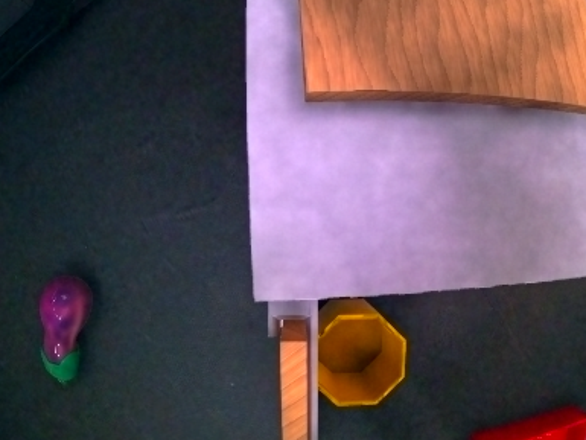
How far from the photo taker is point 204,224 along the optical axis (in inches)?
10.20

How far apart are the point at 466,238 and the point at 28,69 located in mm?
348

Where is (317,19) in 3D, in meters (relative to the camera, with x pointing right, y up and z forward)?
(0.005, 0.047, 0.083)

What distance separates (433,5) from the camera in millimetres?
83

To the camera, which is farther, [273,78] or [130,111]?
[130,111]

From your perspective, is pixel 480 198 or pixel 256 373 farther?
pixel 256 373

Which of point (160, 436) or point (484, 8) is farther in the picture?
point (160, 436)

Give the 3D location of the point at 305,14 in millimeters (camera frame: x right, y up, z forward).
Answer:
(3, 48, 83)

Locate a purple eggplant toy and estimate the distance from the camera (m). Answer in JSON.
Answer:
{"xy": [61, 331], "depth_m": 0.225}

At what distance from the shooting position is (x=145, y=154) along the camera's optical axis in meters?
0.262

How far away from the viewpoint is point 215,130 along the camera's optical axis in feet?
0.859

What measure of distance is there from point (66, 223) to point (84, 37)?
151 mm

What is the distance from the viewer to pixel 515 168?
8.8cm

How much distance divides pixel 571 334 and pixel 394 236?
27.6 centimetres

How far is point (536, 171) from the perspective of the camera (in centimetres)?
8.8

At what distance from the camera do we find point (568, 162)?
0.088 metres

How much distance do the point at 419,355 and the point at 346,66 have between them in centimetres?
22.8

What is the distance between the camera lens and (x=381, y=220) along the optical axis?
0.088 metres
